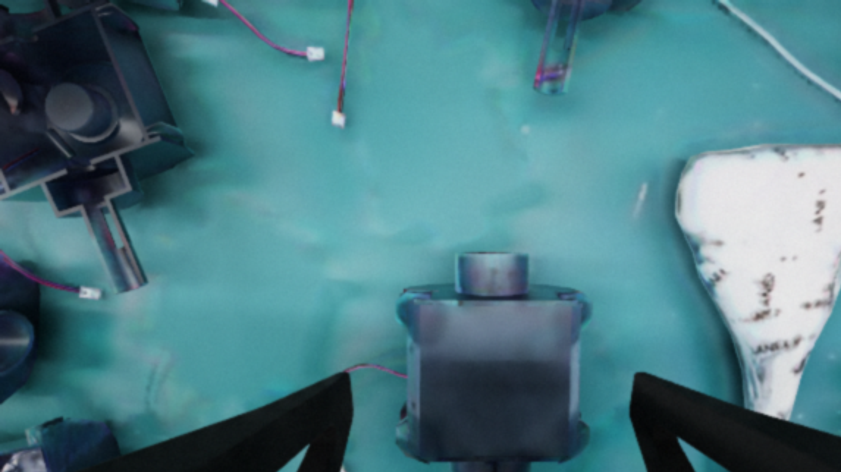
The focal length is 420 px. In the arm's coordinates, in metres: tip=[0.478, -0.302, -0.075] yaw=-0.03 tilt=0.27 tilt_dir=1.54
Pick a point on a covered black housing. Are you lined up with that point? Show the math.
Covered black housing: at (468, 415)
Going straight down, the gripper lands at: (487, 366)
Error right in the picture ~ -0.006 m
Error up in the picture ~ -0.016 m
Picture right, in the arm's axes = (cos(yaw), sin(yaw)) = (cos(-0.03), sin(-0.03)) = (1.000, -0.030)
Picture up, in the arm's axes = (-sin(yaw), cos(yaw)) = (0.030, 1.000)
Move = error right * picture right + error up * picture up = -0.006 * (1.000, -0.030) + (-0.016) * (0.030, 1.000) = (-0.006, -0.016) m
New position = tip + move = (0.478, -0.302) + (-0.006, -0.016) = (0.472, -0.318) m
Distance to move = sqrt((-0.006)**2 + (-0.016)**2) = 0.017 m
Lined up (within 0.02 m)? 0.017 < 0.02, so yes
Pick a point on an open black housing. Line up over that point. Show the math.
Open black housing: at (107, 115)
Going straight down, the gripper lands at: (487, 366)
Error right in the picture ~ -0.155 m
Error up in the picture ~ 0.093 m
Picture right, in the arm's axes = (cos(yaw), sin(yaw)) = (cos(-0.03), sin(-0.03)) = (1.000, -0.030)
Picture up, in the arm's axes = (-sin(yaw), cos(yaw)) = (0.030, 1.000)
Move = error right * picture right + error up * picture up = -0.155 * (1.000, -0.030) + 0.093 * (0.030, 1.000) = (-0.152, 0.098) m
New position = tip + move = (0.478, -0.302) + (-0.152, 0.098) = (0.326, -0.204) m
Distance to move = sqrt((-0.152)**2 + 0.098**2) = 0.181 m
Already lined up (within 0.02 m)? 0.181 >= 0.02, so no
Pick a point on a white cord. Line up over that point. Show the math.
White cord: at (783, 52)
Going straight down, the gripper lands at: (487, 366)
Error right in the picture ~ 0.132 m
Error up in the picture ~ 0.126 m
Picture right, in the arm's axes = (cos(yaw), sin(yaw)) = (cos(-0.03), sin(-0.03)) = (1.000, -0.030)
Picture up, in the arm's axes = (-sin(yaw), cos(yaw)) = (0.030, 1.000)
Move = error right * picture right + error up * picture up = 0.132 * (1.000, -0.030) + 0.126 * (0.030, 1.000) = (0.136, 0.122) m
New position = tip + move = (0.478, -0.302) + (0.136, 0.122) = (0.614, -0.180) m
Distance to move = sqrt(0.136**2 + 0.122**2) = 0.183 m
Already lined up (within 0.02 m)? 0.183 >= 0.02, so no
